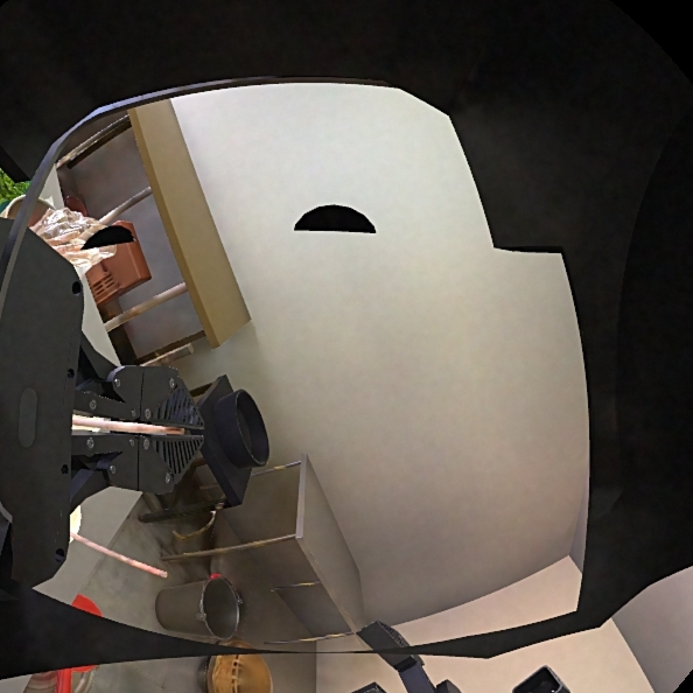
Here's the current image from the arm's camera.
- What is the distance between the spot at (x=210, y=450) and the golden-brown dome at (x=253, y=684), measured point to point? Use cm.
- 130.1 cm
- What is the distance between the dark grey pail at (x=179, y=607) and the spot at (x=71, y=495), measured point to point? Use cm.
- 153.4 cm
- What is the distance between the spot at (x=2, y=175) and the spot at (x=317, y=50), measured point to point? Use cm.
- 59.3 cm
- What is the distance between the spot at (x=105, y=413) and the spot at (x=189, y=422), measured point to point? Use cm.
- 7.8 cm
- Can you tell if the dark grey pail at (x=179, y=607) is more than 43 cm away from the camera?
- yes
- Is the spot at (x=317, y=50) further away from the camera than the golden-brown dome at (x=253, y=684)?
- no
